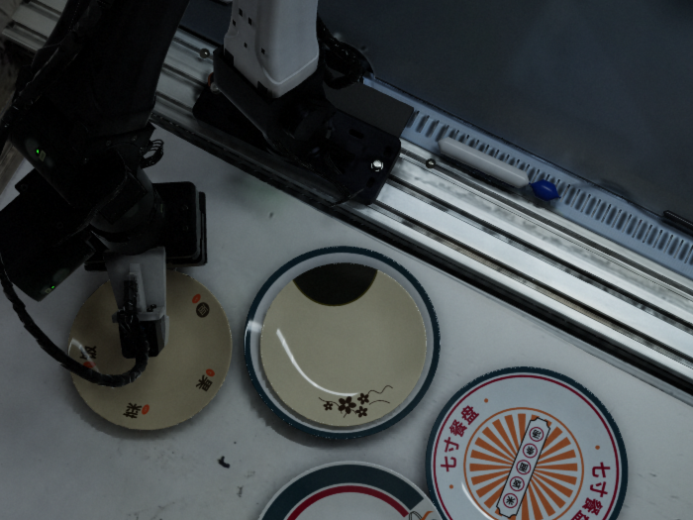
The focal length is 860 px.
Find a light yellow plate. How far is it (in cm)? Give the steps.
Pixel: (324, 322)
Edge pixels: (260, 344), (426, 344)
Size in pixels = 426 − 260 = 166 px
Actual size ≈ 15.4 cm
Depth = focal length × actual size ÷ size in pixels = 860 × 15.4 ÷ 166 = 79.8 cm
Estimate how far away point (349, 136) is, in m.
0.832
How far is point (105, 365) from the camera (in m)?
0.806
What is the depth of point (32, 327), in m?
0.542
